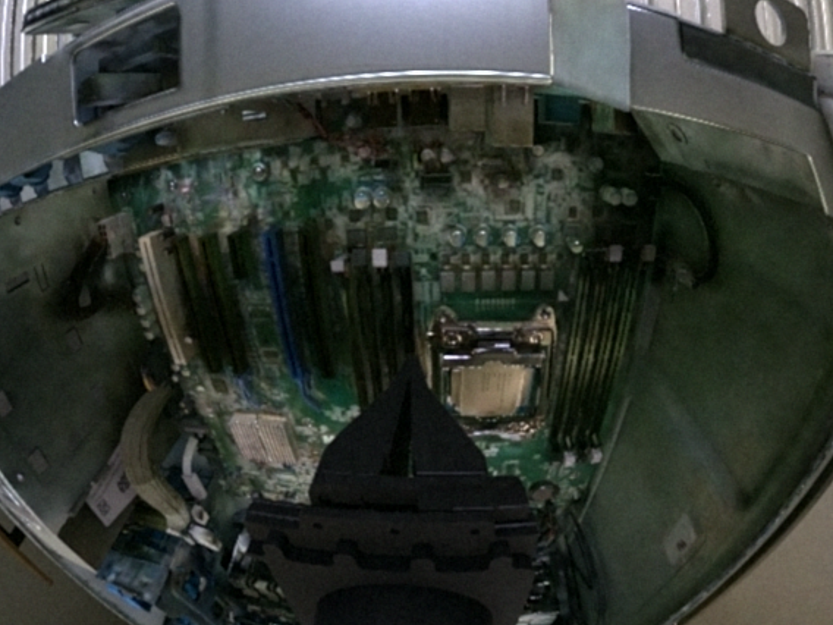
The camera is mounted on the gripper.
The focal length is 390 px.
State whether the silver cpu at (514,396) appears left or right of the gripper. Right
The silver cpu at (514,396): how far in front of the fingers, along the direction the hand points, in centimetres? 4 centimetres
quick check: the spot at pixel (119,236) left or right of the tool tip Left
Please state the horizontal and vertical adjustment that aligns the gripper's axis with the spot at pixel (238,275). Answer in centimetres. 10 centimetres left and 4 centimetres up
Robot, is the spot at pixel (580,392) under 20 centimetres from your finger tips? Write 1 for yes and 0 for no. 1
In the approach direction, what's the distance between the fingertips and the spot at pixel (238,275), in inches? 1 inch
